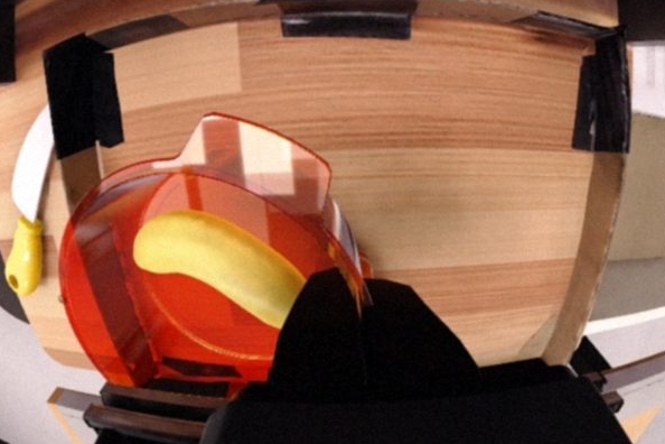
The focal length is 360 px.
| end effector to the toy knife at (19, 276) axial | 55 millimetres |
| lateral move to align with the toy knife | Left 194 millimetres |
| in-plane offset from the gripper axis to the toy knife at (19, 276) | Left 194 millimetres; down 26 millimetres |
